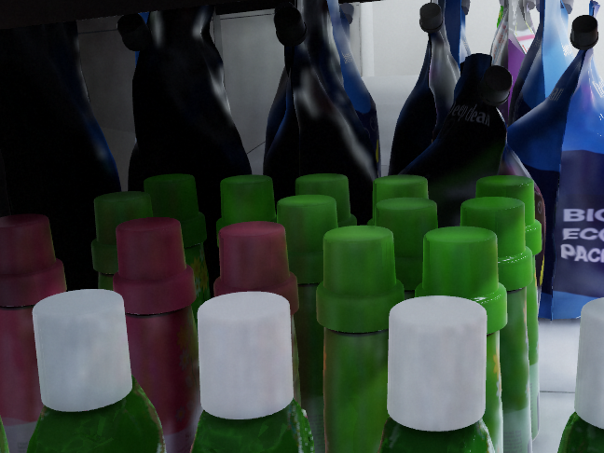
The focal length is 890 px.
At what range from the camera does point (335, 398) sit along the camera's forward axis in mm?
420

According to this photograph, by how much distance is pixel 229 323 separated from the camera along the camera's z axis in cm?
27.4

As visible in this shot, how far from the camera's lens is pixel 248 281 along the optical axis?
434 mm

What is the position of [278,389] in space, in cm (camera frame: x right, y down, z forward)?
(-0.8, 5.2, 28.4)

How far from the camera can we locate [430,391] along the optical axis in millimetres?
264

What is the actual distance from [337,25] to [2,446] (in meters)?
0.887

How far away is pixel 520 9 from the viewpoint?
1.512 meters

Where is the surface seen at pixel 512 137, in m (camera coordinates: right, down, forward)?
(0.176, -0.074, 0.747)

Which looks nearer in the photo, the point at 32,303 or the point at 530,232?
the point at 32,303

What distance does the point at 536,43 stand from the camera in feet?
4.095

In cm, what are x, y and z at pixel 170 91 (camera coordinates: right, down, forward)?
(-9.7, -9.9, 66.0)

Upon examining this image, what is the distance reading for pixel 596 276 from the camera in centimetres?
74.0

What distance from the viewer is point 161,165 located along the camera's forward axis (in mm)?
649

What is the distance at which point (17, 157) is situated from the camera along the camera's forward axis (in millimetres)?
655

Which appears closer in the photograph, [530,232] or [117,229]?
[117,229]

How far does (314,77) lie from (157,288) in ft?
0.821

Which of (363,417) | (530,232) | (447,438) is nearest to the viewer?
(447,438)

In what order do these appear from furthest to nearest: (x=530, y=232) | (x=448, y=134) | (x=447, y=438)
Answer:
1. (x=448, y=134)
2. (x=530, y=232)
3. (x=447, y=438)

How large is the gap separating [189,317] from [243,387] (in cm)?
20.2

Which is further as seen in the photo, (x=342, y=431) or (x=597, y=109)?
(x=597, y=109)

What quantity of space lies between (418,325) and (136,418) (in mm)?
109

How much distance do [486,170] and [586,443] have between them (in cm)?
36.3

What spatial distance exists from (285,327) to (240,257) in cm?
15.2
